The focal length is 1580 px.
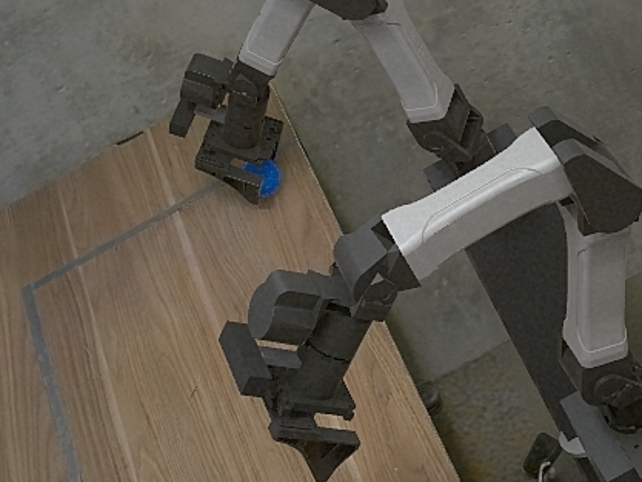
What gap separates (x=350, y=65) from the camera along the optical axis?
267.1 cm

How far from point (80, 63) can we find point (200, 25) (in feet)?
0.659

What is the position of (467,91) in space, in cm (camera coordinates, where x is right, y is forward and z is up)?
(25.6, 276.6, 26.2)

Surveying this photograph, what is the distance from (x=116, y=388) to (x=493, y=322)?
108.9 cm

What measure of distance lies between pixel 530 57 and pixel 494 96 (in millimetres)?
93

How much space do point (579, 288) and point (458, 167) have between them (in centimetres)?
53.8

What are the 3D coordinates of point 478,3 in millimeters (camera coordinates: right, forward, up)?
(264, 2659, 399)

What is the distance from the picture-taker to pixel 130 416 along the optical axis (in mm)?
2205

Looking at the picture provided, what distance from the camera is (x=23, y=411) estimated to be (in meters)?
2.300

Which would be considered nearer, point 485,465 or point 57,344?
point 57,344

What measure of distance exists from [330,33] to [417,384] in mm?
871

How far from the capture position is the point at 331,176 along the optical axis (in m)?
2.807

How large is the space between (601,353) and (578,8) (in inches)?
44.34

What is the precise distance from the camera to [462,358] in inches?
125.06

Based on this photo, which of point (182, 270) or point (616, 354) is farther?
point (182, 270)

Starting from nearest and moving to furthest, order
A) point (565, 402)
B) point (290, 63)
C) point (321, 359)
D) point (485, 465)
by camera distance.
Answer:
1. point (321, 359)
2. point (565, 402)
3. point (290, 63)
4. point (485, 465)

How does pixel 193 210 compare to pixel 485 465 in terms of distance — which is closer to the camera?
pixel 193 210

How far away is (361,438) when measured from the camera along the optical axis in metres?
2.008

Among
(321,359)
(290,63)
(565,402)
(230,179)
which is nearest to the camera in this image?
(321,359)

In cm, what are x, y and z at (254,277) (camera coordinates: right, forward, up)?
(-9.6, 228.8, -5.3)

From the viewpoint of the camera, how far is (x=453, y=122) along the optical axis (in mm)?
2129

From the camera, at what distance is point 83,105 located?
8.495ft

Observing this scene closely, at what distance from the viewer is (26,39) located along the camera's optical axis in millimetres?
2490
